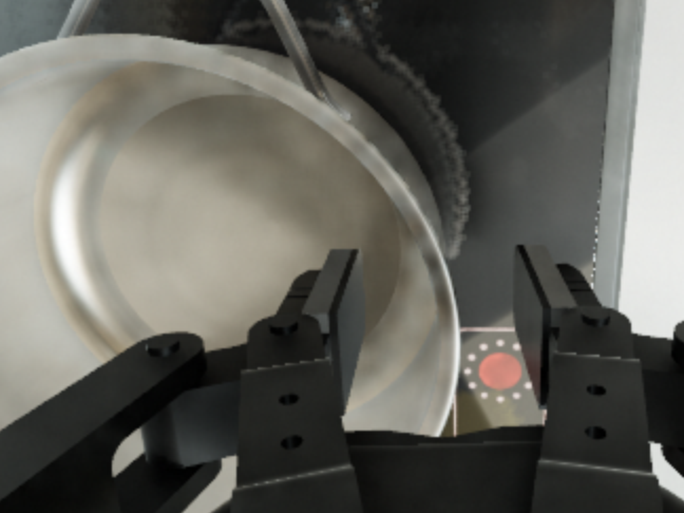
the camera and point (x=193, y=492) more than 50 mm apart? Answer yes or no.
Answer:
Yes.
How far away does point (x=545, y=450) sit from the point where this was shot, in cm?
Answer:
Looks like 7.1 cm.
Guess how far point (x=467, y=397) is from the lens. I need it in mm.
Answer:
198 mm.
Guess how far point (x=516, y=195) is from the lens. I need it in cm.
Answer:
It's about 17.0 cm away.
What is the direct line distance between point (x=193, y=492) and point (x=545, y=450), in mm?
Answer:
65 mm
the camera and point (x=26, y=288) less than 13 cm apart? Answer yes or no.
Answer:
No.
